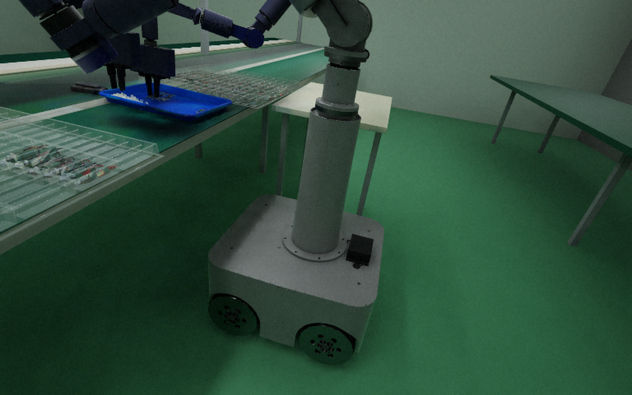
Input: Which is the more faraway one, the dark elongated block @ (94, 88) or the clear compartment tray @ (54, 193)?
Output: Of the pair the dark elongated block @ (94, 88) and the clear compartment tray @ (54, 193), the one farther out is the dark elongated block.
Input: From the camera, how far is the blue tray @ (178, 104)?
Output: The depth of the blue tray @ (178, 104) is 1083 millimeters.
Input: How far is it from the spot at (264, 51) over to the clear compartment tray @ (54, 193)?
Output: The straight-line distance between the spot at (264, 51) and the clear compartment tray @ (54, 193) is 2611 millimeters.
Input: Would you say the spot at (350, 259) or the spot at (264, 51) is farther from the camera?
Output: Between the spot at (350, 259) and the spot at (264, 51), the more distant from the lens is the spot at (264, 51).
Input: How far from the camera would you say the spot at (236, 190) is?
Output: In camera coordinates, the spot at (236, 190) has a depth of 2160 millimeters.
